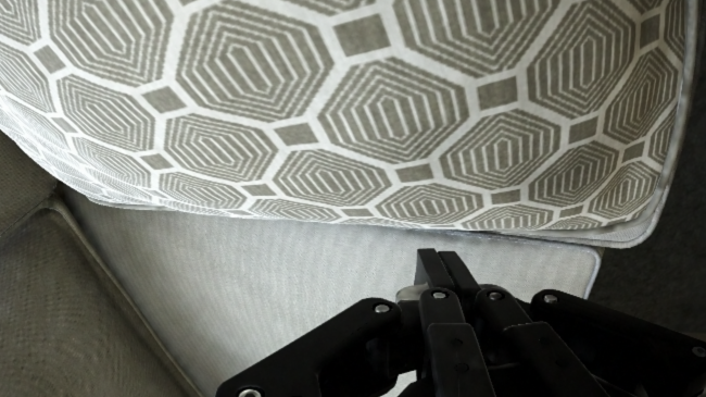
Relative to the jaws and in their own frame, point (508, 207) is 0.037 m right, 0.021 m up and 0.021 m forward.
The axial distance from the jaws to point (173, 228) is 0.277 m.
With respect to the fingers, point (173, 228) is located on the left.
Point (461, 247) is positioned to the gripper's right.
The axial distance from the jaws to point (461, 247) is 0.162 m.
